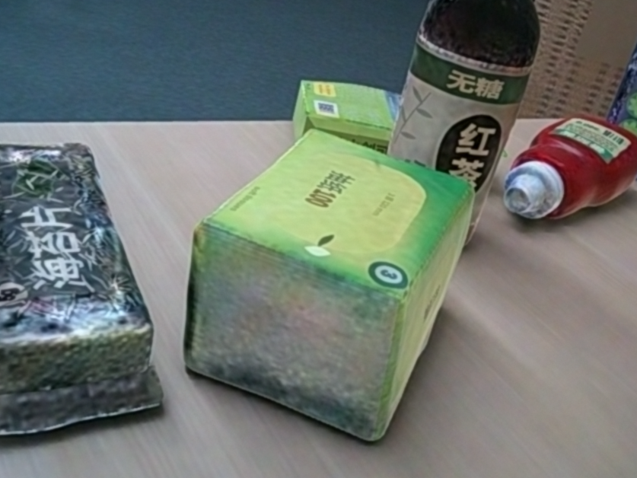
- I want the one farther from the camera, the dark patterned package @ 32,361 or the spot at 496,23.
Options: the spot at 496,23 | the dark patterned package @ 32,361
- the spot at 496,23
- Could you estimate how far the green tissue pack @ 356,316 is from the camera?
Options: 55.2 in | 19.3 in | 32.6 in | 11.4 in
- 11.4 in
- what depth is the spot at 512,147 at
Options: 52.3 in | 26.6 in
- 26.6 in
- Find the distance between the spot at 628,51 and the camera.
Options: 90.1 in | 45.4 in
- 45.4 in
